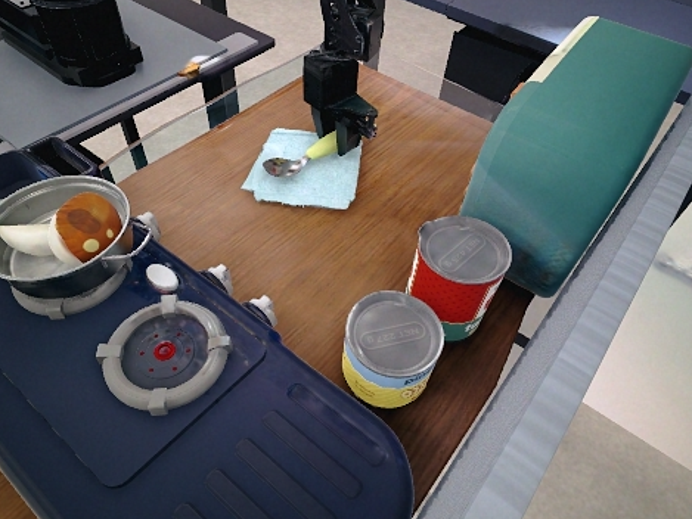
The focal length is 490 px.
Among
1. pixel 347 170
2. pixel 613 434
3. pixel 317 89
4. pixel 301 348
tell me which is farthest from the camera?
pixel 613 434

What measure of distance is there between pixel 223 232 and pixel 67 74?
327 millimetres

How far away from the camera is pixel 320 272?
44.0 centimetres

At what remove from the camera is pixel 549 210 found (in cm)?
35.3

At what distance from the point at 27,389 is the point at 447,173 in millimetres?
427

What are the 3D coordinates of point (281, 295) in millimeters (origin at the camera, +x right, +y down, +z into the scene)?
(-56, 31, 421)

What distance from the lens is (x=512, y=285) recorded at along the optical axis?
1.454 ft

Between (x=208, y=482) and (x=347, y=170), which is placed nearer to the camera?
(x=208, y=482)

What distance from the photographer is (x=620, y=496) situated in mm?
986

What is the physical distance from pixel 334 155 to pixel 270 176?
7.6 cm

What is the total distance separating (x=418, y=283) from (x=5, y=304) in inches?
11.72

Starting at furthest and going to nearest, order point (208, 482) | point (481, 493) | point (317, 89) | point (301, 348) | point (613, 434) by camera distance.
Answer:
point (613, 434), point (317, 89), point (301, 348), point (208, 482), point (481, 493)

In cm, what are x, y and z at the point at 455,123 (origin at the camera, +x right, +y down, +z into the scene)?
(13.3, -16.6, 59.9)

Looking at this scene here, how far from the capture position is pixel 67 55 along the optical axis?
1.869 ft

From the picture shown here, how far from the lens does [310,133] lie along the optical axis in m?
0.560

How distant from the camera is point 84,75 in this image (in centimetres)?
57.9

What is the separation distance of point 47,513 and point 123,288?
0.494 feet

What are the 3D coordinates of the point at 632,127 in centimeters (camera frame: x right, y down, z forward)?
(19.4, -9.0, 33.5)

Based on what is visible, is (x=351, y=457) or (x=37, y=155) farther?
(x=37, y=155)

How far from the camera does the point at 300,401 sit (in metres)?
0.314

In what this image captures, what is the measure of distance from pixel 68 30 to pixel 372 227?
0.411 metres

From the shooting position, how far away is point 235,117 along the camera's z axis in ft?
1.907

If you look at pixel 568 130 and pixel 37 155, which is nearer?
pixel 568 130
